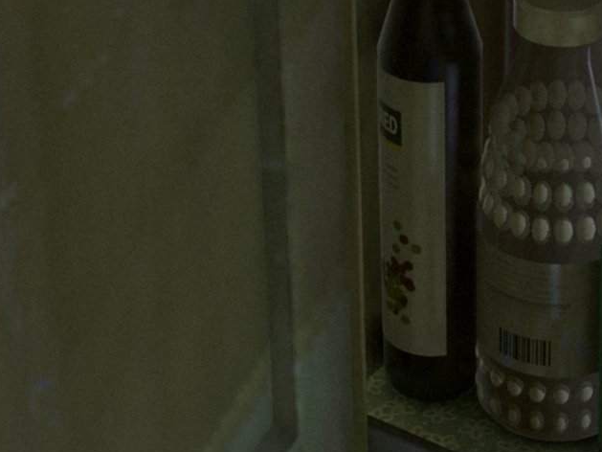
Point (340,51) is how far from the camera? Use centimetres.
115.0cm
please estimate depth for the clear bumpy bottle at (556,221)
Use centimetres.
119.3cm
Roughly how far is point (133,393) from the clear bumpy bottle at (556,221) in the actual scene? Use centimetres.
23.5cm
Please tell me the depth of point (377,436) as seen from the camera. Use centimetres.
127.0cm
